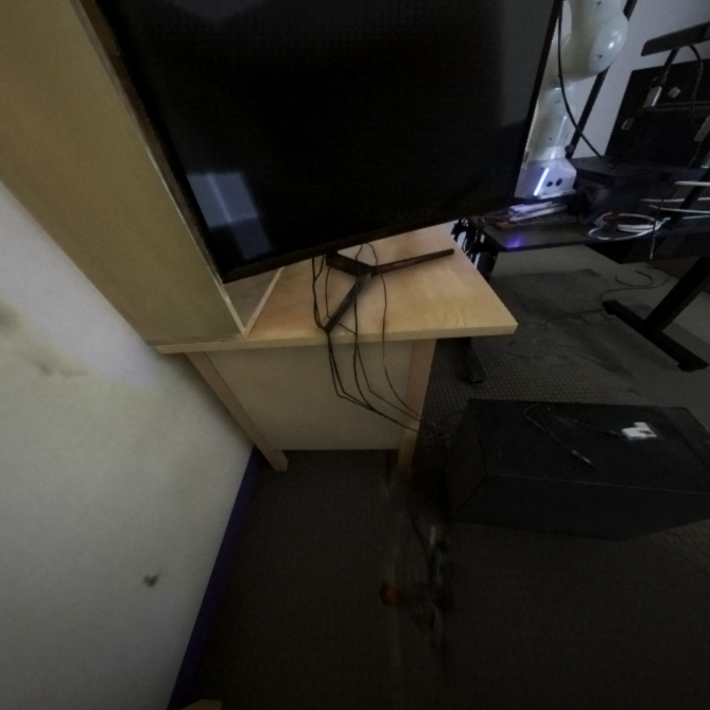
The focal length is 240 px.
nearest to cam (the point at <79, 694>|the point at <446, 659>) = point at <79, 694>
nearest to cam (the point at <475, 346>|the point at <546, 111>) = point at <546, 111>
nearest to cam (the point at <10, 237>|the point at <215, 457>) = point at <10, 237>
